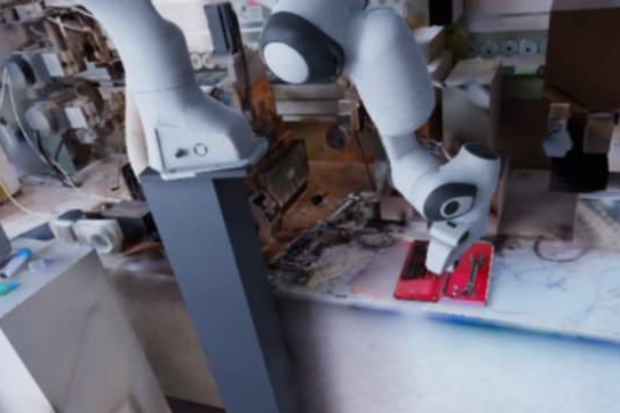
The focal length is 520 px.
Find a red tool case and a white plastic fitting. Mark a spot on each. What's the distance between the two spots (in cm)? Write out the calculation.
Red tool case: at (428, 293), depth ~ 117.7 cm
White plastic fitting: at (74, 230), depth ~ 150.5 cm
Difference across the image ~ 98.4 cm
Depth difference = 150.5 - 117.7 = 32.8 cm
Straight-line distance = sqrt(difference across the image**2 + depth difference**2) = sqrt(98.4**2 + 32.8**2) = 103.7 cm
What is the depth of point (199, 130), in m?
0.897
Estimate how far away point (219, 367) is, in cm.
122.5
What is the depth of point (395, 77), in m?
0.739
